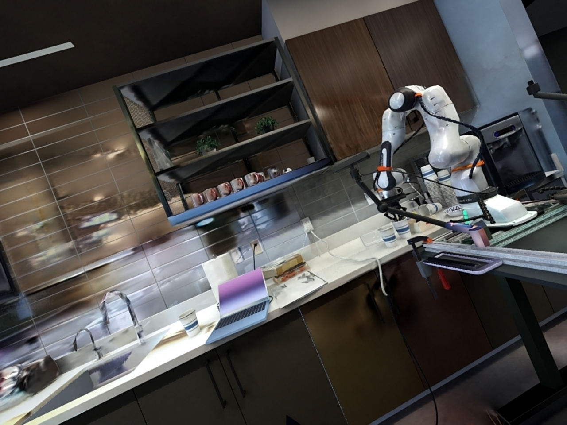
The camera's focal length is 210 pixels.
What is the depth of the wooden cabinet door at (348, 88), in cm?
147.0
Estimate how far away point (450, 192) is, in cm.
141.4
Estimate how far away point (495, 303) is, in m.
1.179
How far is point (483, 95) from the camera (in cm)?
149.9
